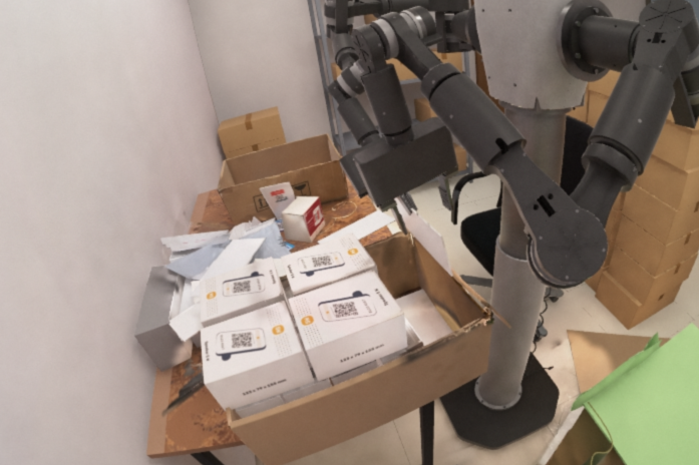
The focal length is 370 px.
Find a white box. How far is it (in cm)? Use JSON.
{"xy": [321, 265], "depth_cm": 67.9}
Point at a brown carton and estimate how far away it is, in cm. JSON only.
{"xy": [453, 362], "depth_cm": 63.1}
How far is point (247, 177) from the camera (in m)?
1.621
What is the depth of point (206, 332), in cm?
57.0
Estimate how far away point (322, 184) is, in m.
1.356
